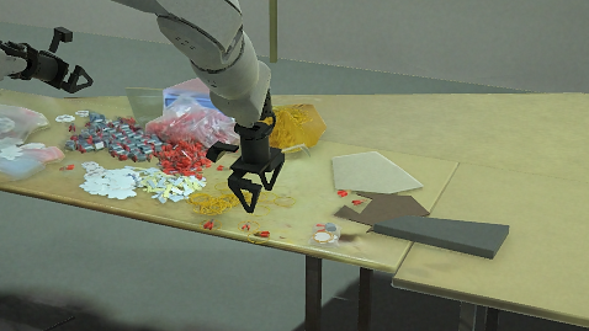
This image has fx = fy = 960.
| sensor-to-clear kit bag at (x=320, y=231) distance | 1.97 m |
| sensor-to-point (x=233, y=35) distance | 1.42 m |
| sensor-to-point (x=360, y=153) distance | 2.35 m |
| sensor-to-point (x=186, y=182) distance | 2.18 m |
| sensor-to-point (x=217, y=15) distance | 1.38 m |
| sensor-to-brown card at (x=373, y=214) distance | 2.06 m |
